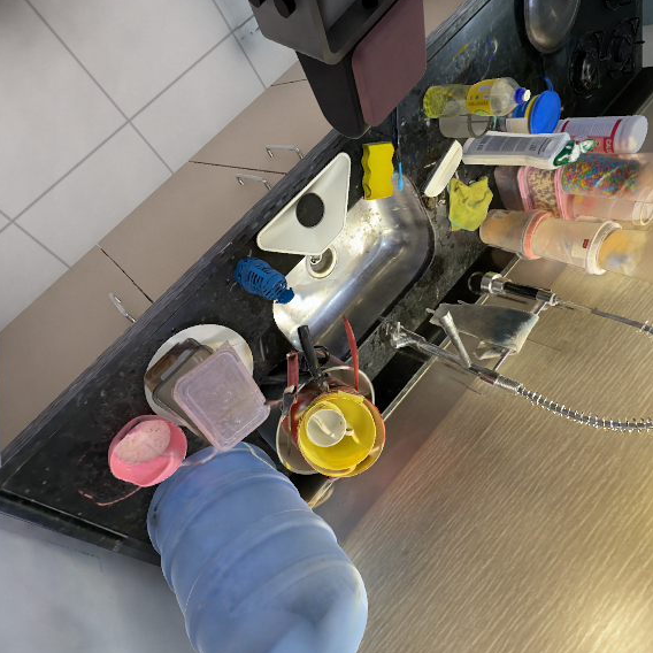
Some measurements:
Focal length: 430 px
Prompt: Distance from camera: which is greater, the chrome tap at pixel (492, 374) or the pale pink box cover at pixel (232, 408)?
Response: chrome tap

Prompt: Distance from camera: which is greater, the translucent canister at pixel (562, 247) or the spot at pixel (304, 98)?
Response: spot at pixel (304, 98)

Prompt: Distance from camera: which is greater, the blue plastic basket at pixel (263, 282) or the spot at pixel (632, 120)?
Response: spot at pixel (632, 120)

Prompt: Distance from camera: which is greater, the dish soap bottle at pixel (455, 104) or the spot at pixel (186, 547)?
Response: dish soap bottle at pixel (455, 104)

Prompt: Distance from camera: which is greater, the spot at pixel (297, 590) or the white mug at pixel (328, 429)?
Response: white mug at pixel (328, 429)

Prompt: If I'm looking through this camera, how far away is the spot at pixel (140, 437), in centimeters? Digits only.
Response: 78.9

